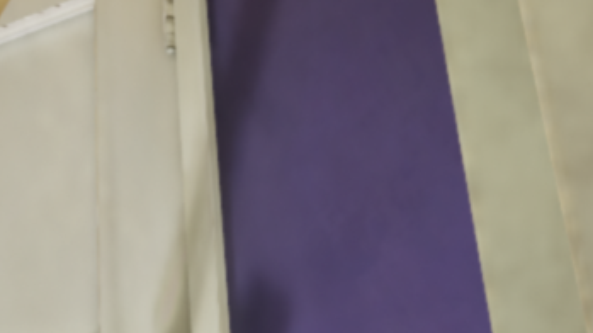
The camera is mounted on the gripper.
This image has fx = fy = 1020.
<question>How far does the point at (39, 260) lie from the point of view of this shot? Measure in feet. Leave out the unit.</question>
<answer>4.4</answer>
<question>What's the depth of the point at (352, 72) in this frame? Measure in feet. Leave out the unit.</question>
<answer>3.9</answer>
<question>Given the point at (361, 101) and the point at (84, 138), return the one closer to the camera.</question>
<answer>point at (361, 101)</answer>
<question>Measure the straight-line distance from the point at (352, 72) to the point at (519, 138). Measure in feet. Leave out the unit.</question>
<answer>2.9</answer>
